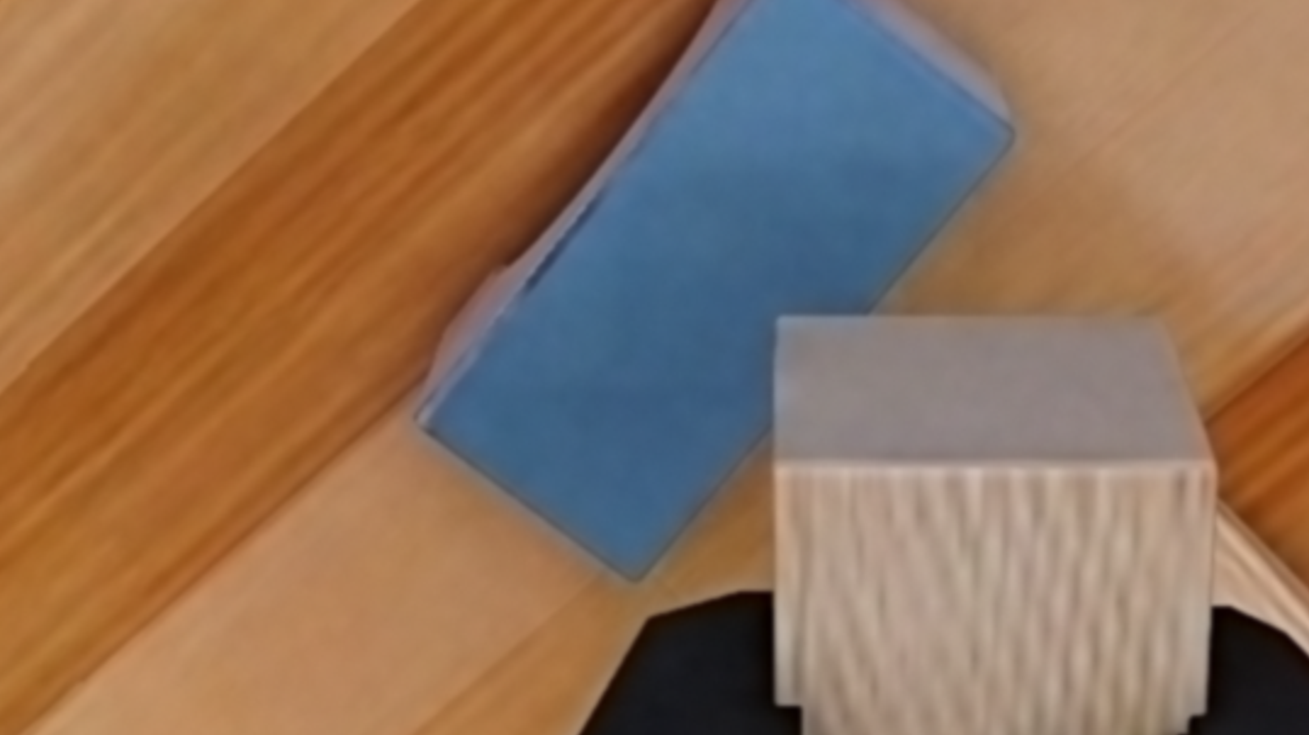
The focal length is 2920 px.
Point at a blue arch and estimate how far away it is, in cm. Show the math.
Position in the image: (609, 300)
Endpoints: (517, 501), (914, 6)
Size in pixels = sqrt((914 - 517)^2 + (501 - 6)^2) = 635 px
Actual size: about 6.4 cm
Distance from the camera = focal length * actual size / size in pixels = 2920 * 6.4 / 635 = 29.4 cm
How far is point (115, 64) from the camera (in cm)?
31.1
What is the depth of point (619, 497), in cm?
29.5
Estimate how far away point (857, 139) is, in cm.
28.3
